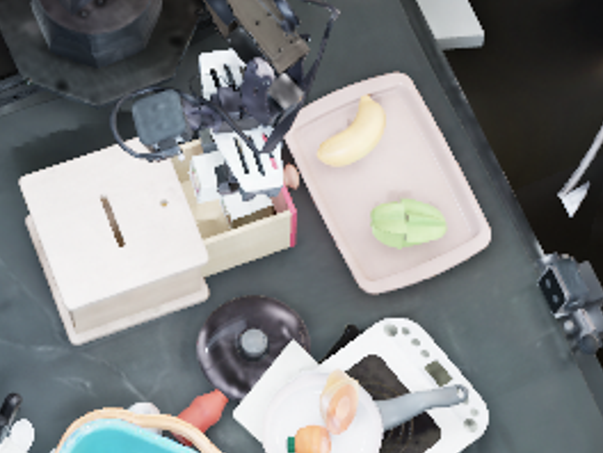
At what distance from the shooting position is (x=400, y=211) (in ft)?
9.609

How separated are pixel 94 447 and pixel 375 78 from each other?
1.704 feet

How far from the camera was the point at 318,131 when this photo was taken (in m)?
3.009

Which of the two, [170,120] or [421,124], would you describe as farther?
[421,124]

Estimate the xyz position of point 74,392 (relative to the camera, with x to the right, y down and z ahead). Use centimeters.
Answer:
(-22.7, 16.6, 290.0)

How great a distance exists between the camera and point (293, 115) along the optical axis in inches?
106.33

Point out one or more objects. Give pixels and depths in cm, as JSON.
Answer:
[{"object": "yellow banana", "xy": [350, 138], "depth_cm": 296.9}, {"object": "dark round pot lid", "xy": [250, 319], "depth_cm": 291.8}, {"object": "white toy frying pan", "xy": [277, 426], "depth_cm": 285.1}]

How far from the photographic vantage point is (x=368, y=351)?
2.887m

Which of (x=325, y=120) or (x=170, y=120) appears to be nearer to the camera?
(x=170, y=120)

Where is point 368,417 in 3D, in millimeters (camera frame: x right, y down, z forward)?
(66, 188, 2854)

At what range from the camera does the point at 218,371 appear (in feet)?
9.505

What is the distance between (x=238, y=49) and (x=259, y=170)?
0.502 ft

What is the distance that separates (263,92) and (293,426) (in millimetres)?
377

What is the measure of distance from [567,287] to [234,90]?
1.388 ft

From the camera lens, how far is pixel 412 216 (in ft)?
9.593

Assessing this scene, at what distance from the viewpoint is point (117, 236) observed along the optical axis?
2.953 metres

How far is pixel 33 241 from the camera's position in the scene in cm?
295.1
